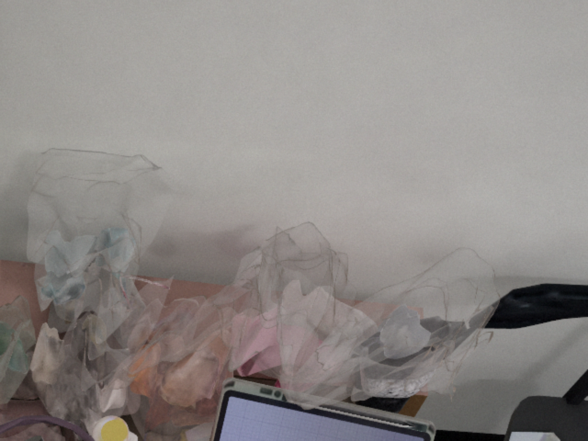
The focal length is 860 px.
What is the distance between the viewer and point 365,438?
1009 millimetres

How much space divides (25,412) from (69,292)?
15.6 centimetres

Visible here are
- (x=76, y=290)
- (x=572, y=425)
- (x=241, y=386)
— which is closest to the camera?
(x=241, y=386)

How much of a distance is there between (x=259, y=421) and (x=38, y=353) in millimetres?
287

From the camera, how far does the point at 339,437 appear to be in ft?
3.308

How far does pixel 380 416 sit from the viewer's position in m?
1.001

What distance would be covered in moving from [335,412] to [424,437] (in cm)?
10.9

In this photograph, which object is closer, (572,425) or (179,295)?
(179,295)

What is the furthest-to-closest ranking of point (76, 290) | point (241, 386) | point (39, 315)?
point (39, 315), point (76, 290), point (241, 386)

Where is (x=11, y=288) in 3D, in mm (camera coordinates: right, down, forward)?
(-393, 95, 1193)

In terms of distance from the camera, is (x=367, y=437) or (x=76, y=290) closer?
(x=367, y=437)

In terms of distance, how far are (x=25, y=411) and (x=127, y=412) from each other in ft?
0.396

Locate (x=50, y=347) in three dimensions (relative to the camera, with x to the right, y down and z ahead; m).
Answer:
(-0.301, 0.157, 1.058)

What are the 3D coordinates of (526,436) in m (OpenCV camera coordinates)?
(0.365, 0.339, 1.342)

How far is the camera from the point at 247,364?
3.580 ft

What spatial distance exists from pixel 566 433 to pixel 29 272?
860 mm

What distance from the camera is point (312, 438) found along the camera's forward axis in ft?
3.308

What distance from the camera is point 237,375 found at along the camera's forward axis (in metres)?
1.164

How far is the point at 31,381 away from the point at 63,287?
0.401ft

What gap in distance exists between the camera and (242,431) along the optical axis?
1.006 m

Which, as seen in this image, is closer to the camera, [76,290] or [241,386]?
[241,386]

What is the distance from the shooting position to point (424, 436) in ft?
3.309

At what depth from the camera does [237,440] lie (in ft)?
3.307
